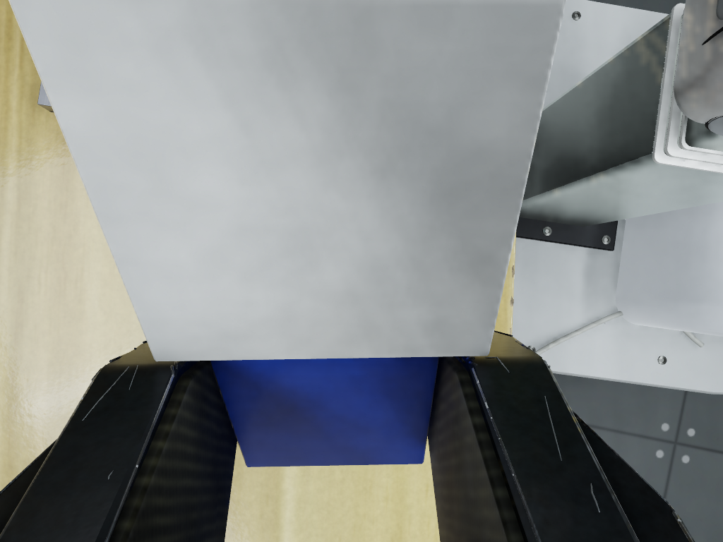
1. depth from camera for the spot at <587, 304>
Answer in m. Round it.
Depth: 0.82 m.
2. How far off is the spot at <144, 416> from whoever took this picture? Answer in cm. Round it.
Estimated at 5 cm.
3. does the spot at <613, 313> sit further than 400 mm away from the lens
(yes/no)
yes
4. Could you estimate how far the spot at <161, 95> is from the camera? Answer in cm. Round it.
4 cm or so.
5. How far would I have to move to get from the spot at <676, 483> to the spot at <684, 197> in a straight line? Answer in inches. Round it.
About 28 in apart.
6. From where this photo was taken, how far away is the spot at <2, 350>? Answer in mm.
252 mm from the camera.
